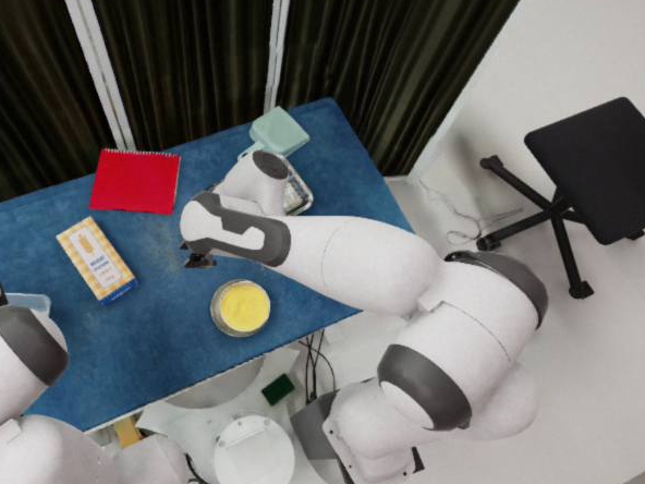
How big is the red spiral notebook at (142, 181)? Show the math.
Actual span ≈ 21.8 cm
Endpoints: (95, 178), (177, 184)
Apparent span = √((177 - 95)² + (184 - 178)²) = 82 px
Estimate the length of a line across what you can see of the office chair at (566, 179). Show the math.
Actual span ≈ 45.2 cm
Endpoints: (524, 137), (624, 238)
Apparent span = √((624 - 524)² + (238 - 137)²) = 142 px
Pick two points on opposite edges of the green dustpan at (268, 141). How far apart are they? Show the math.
Actual span ≈ 11.6 cm
Endpoints: (253, 121), (277, 153)
Apparent span = √((277 - 253)² + (153 - 121)²) = 40 px
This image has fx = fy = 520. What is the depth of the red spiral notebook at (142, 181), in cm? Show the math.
Depth = focal length · actual span / apparent span = 520 · 21.8 / 82 = 138.2 cm
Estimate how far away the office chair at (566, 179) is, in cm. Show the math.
Depth = focal length · actual span / apparent span = 520 · 45.2 / 142 = 165.5 cm
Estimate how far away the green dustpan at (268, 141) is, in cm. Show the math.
Depth = focal length · actual span / apparent span = 520 · 11.6 / 40 = 150.8 cm
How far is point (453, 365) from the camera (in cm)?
52.1
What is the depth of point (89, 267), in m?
1.247
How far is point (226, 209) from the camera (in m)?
0.756
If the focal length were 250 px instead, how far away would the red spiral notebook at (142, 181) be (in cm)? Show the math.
Depth = focal length · actual span / apparent span = 250 · 21.8 / 82 = 66.5 cm
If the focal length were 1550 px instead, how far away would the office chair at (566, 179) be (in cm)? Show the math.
Depth = focal length · actual span / apparent span = 1550 · 45.2 / 142 = 493.4 cm
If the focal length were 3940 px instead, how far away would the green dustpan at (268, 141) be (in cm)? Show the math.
Depth = focal length · actual span / apparent span = 3940 · 11.6 / 40 = 1142.6 cm
